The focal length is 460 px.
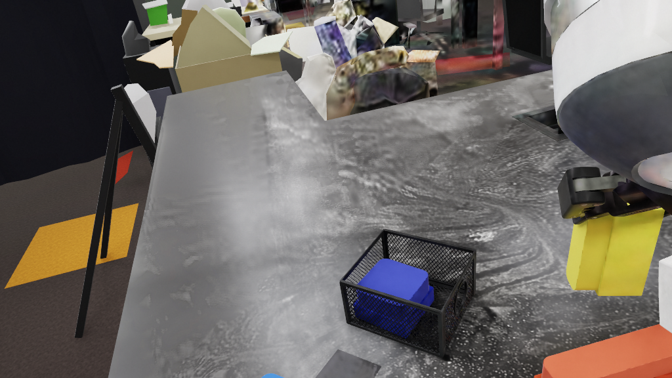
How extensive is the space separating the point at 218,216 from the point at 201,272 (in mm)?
139

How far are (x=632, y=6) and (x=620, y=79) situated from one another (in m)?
0.021

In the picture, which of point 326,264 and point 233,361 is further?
point 326,264

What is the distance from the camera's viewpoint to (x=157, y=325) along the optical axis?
1.743ft

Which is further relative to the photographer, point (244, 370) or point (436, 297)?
point (436, 297)

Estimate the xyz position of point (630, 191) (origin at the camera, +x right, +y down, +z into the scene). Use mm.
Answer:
(201, 2, 313)

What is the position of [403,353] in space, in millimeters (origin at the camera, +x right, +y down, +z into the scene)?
(67, 161, 450)

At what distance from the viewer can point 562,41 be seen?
0.547 ft

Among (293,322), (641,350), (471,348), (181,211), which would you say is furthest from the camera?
(181,211)

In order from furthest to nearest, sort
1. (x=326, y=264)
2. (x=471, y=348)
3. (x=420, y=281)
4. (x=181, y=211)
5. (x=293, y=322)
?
(x=181, y=211)
(x=326, y=264)
(x=293, y=322)
(x=420, y=281)
(x=471, y=348)

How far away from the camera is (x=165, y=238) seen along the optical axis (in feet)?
2.276

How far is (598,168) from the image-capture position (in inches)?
13.03

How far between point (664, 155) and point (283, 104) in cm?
107.5

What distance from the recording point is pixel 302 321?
506 mm

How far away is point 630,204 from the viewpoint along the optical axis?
1.103ft

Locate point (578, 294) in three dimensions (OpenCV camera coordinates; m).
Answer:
(0.257, 0.112, 0.485)

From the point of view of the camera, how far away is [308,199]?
0.739 metres

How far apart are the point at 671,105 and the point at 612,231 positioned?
1.001 ft

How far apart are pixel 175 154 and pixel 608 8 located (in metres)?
0.940

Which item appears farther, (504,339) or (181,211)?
(181,211)

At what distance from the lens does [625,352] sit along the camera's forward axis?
350 mm

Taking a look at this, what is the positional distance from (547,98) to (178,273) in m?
0.811

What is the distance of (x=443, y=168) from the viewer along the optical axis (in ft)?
2.515
